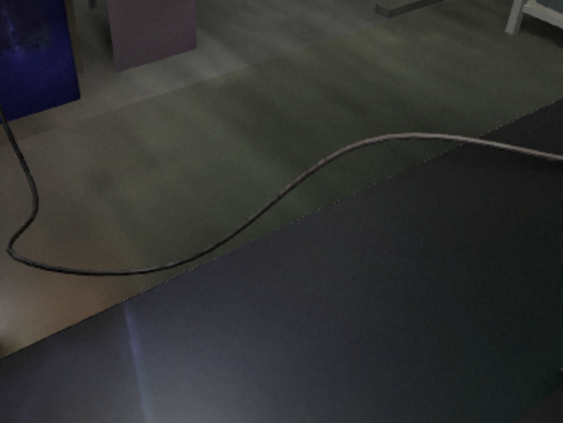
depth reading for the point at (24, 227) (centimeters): 47
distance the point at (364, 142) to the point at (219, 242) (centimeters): 13
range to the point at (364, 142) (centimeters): 44
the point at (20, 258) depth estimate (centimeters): 44
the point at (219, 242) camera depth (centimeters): 49
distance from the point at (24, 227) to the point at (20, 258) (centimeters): 4
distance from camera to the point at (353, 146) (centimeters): 45
